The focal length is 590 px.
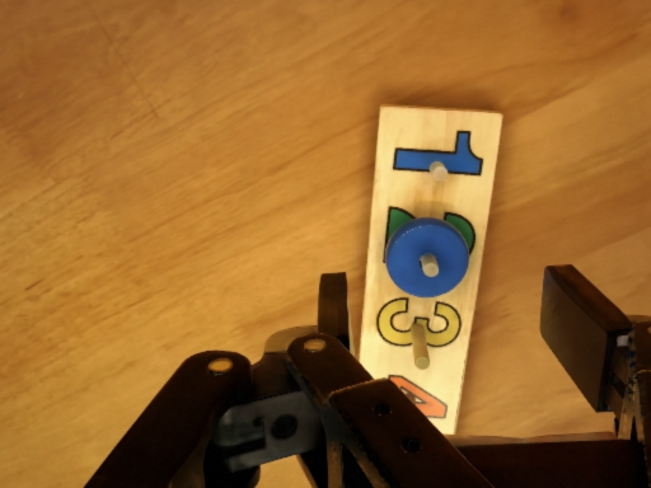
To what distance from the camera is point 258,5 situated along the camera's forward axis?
10.11 inches

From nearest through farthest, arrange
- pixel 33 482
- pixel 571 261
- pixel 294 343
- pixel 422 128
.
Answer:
1. pixel 294 343
2. pixel 422 128
3. pixel 571 261
4. pixel 33 482

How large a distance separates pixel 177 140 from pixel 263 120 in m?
0.043

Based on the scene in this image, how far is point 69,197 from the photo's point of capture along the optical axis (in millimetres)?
292

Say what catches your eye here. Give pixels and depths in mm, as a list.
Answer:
- blue ring [413,249]: 268 mm

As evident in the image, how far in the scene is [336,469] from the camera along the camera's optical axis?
9.9 centimetres

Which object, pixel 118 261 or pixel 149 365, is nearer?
pixel 118 261

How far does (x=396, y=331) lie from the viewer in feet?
0.967

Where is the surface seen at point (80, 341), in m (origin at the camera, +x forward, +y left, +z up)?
(0.320, 0.133, -0.053)

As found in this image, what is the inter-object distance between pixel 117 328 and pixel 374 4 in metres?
0.208

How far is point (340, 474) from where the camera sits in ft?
0.318

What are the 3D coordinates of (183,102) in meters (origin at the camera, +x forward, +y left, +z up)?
(0.273, 0.065, 0.065)

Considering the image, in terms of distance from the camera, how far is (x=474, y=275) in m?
0.282

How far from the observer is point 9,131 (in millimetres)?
282

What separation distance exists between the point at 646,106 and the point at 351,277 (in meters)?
0.156

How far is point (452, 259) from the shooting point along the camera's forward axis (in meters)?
0.269

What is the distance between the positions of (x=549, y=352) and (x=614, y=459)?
0.233 meters
